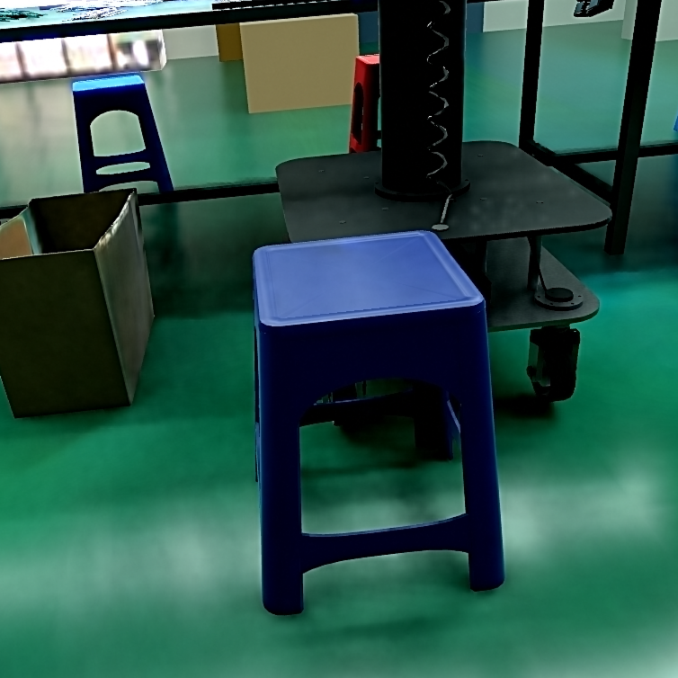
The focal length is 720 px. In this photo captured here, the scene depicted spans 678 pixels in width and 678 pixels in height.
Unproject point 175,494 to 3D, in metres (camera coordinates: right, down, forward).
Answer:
(-0.293, 0.278, 1.275)

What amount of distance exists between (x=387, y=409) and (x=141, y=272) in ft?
2.647

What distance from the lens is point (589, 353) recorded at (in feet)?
5.400

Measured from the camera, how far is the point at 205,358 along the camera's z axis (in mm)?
1712

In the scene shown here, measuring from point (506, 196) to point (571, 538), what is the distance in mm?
629

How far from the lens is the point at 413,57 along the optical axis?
127.6 centimetres

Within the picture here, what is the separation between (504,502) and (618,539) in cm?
18.1

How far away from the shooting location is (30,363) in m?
1.463

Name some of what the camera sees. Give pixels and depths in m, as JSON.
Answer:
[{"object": "green strips", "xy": [2, 16], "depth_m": 1.808}, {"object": "brown cardboard box", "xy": [91, 340], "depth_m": 1.455}]

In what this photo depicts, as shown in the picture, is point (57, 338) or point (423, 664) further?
point (57, 338)

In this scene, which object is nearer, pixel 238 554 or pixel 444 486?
pixel 238 554

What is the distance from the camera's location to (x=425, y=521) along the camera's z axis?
118.8cm

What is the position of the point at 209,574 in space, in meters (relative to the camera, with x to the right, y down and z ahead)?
(-0.202, 0.365, 1.103)

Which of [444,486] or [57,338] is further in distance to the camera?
[57,338]

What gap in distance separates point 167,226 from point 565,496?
6.016 ft

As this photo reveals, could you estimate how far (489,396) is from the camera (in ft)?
3.092

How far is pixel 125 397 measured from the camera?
5.013ft

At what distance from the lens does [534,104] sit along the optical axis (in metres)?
2.665
